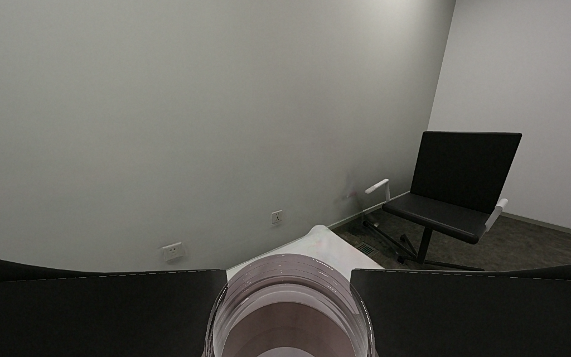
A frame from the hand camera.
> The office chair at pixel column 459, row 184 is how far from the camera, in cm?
Around 113.6 centimetres
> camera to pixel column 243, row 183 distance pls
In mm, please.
Around 1103 millimetres
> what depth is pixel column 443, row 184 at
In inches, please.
Around 47.4 inches
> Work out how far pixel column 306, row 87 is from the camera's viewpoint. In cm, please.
Around 119.8 centimetres
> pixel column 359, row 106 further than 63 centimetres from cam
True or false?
True
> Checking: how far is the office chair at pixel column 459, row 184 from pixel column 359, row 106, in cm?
Around 92.5 centimetres
